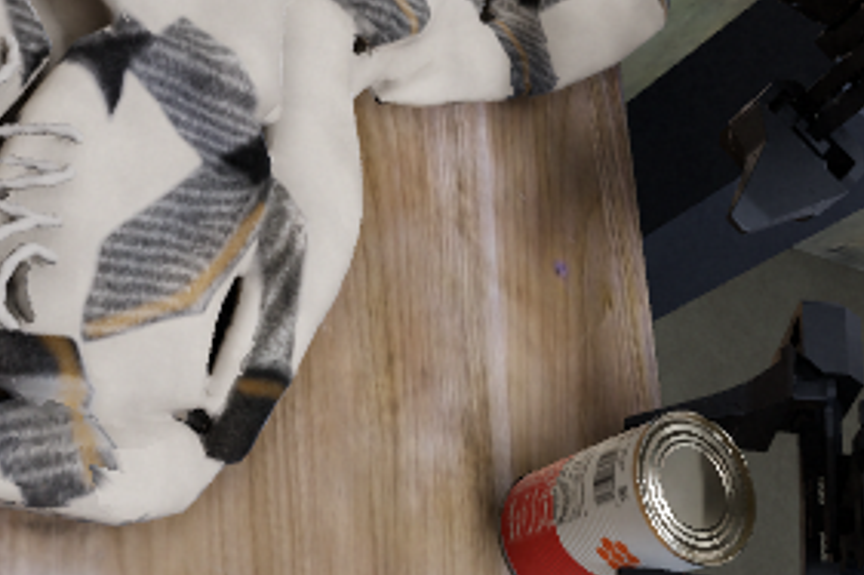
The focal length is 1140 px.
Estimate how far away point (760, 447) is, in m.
0.532
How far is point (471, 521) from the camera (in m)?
0.540
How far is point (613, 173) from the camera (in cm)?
67.4
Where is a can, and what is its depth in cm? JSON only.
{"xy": [625, 518], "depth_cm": 47.0}
